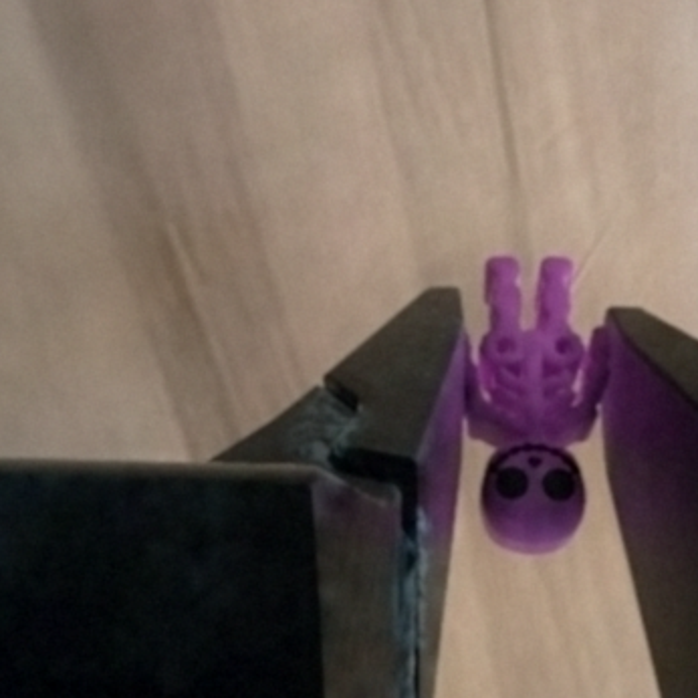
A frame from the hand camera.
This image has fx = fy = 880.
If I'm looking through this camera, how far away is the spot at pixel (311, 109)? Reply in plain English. Looks like 12.6 centimeters.
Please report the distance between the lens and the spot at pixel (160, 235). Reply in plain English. I'd estimate 11.6 centimeters.
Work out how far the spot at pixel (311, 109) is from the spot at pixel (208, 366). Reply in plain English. ~3.9 centimeters
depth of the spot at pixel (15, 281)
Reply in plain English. About 10.7 centimeters.
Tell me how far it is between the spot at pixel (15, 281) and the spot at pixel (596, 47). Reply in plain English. That's roughly 11.1 centimeters.
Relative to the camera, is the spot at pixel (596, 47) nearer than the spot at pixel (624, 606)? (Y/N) Y
